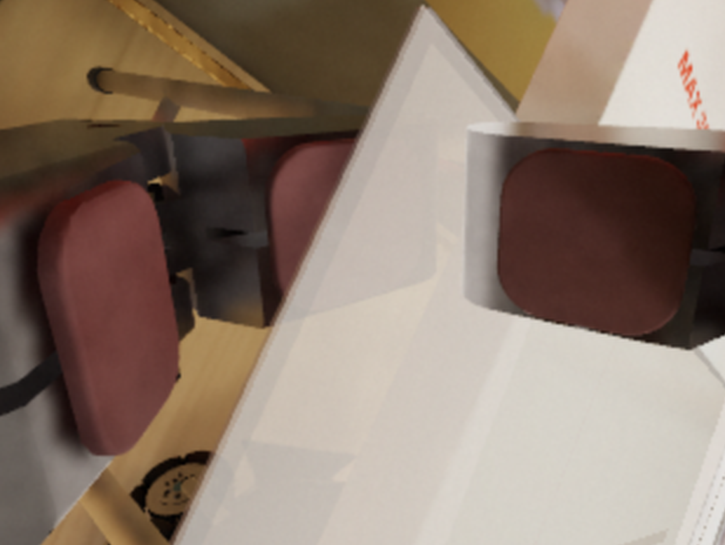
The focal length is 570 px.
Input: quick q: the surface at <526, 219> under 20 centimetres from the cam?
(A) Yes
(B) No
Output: A
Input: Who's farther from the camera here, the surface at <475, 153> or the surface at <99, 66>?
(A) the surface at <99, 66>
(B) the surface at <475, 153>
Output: A
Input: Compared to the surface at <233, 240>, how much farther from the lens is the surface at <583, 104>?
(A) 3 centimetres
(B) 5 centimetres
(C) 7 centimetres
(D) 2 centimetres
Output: C
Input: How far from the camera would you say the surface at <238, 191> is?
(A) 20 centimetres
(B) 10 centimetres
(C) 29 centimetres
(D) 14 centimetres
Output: B
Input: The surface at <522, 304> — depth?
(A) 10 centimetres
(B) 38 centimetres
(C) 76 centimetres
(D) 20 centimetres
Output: A
